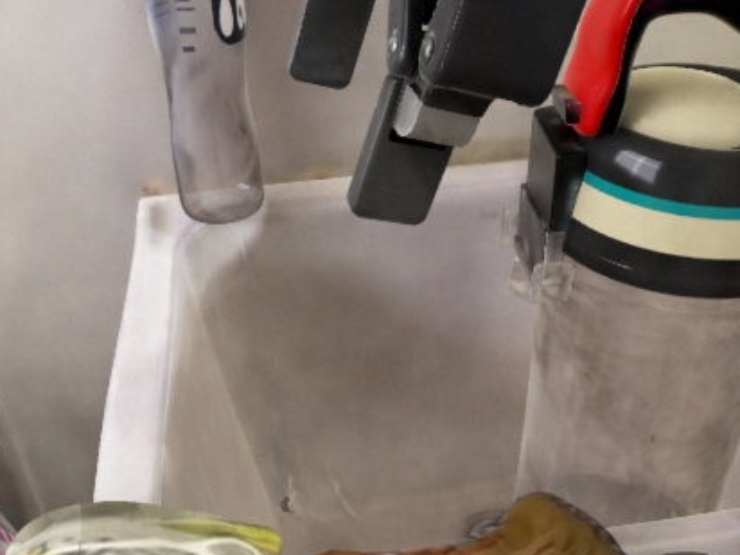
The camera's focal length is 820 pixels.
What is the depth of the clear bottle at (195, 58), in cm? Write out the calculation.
Real size ~ 5.2 cm
Edge pixels: (159, 64), (245, 52)
Size in pixels = sqrt((245 - 159)**2 + (64 - 52)**2) = 87 px
Distance from the camera = focal length * real size / size in pixels = 820 * 5.2 / 87 = 49.0 cm
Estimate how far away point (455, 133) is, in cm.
18.9
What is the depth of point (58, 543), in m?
0.290
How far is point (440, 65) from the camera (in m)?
0.162
